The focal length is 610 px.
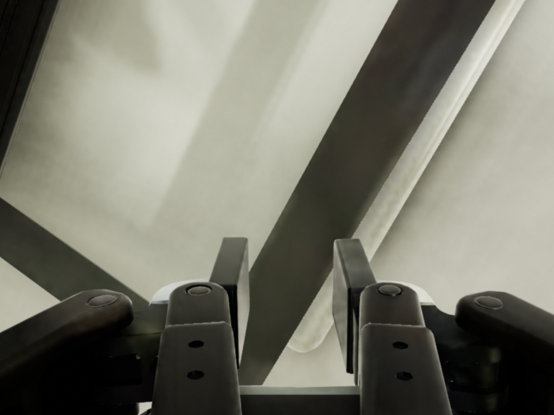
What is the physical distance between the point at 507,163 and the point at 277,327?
11.6cm

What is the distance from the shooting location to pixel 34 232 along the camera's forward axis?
10.60 inches

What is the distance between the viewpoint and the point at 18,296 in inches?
12.91

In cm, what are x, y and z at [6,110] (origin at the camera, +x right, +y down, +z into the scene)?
(-11.5, -4.1, 26.1)

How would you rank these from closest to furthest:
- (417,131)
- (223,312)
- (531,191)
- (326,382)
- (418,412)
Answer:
(418,412) < (223,312) < (417,131) < (531,191) < (326,382)

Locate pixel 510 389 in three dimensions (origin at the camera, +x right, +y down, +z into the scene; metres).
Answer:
(0.048, 0.037, 0.125)

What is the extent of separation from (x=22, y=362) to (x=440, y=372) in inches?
2.59

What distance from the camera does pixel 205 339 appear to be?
0.10 metres

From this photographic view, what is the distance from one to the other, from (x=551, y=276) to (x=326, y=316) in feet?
0.32

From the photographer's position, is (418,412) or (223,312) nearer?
(418,412)

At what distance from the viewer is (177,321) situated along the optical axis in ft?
0.36

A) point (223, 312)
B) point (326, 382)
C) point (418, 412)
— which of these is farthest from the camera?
point (326, 382)

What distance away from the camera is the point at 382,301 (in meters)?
0.12

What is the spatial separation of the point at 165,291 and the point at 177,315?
0.081 ft

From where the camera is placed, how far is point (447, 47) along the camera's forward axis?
0.637 feet

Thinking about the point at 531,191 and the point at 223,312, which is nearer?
the point at 223,312

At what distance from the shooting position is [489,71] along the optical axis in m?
0.24

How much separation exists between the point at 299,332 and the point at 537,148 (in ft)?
0.41

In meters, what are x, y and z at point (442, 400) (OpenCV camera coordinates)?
(0.022, 0.026, 0.081)

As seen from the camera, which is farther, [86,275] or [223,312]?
[86,275]

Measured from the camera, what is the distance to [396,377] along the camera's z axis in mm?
86

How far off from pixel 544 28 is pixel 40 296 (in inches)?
10.68

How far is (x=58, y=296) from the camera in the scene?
10.70 inches
